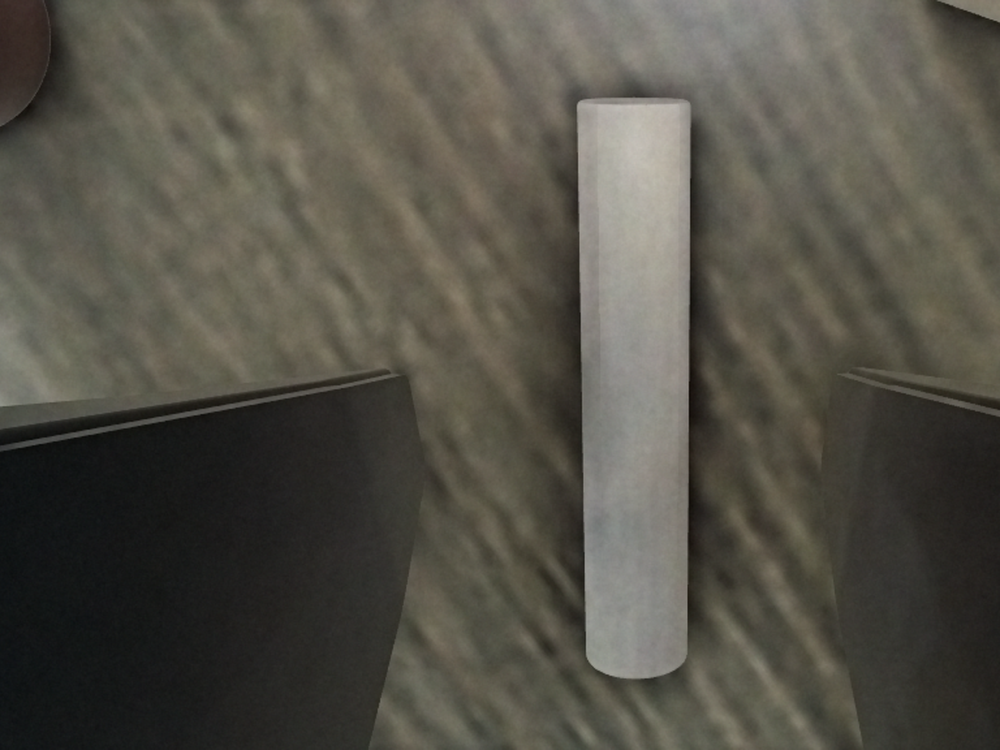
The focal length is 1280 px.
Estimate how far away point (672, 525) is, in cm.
10.6
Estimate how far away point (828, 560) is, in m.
0.12
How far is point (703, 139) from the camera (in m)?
0.10
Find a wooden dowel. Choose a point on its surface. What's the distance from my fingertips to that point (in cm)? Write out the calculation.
Where the fingertips would meet: at (621, 417), depth ≈ 10.2 cm
Wooden dowel: at (623, 218), depth ≈ 9.8 cm
Ahead = object depth - fingertip depth = 9.8 - 10.2 = -0.4 cm
Right of the fingertips ≈ 0.0 cm
Down from the fingertips ≈ -1.5 cm
Straight-line distance = √(ahead² + right² + down²) = √((-0.4)² + 0.0² + (-1.5)²) = 1.6 cm
